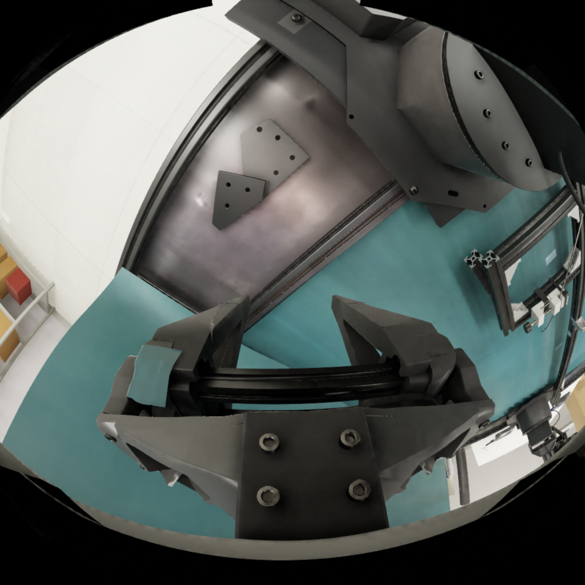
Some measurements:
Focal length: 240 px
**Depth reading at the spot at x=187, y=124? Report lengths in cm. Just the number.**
16.1

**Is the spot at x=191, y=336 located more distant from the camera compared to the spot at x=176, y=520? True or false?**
false

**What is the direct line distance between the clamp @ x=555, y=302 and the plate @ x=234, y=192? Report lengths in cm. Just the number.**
42.4

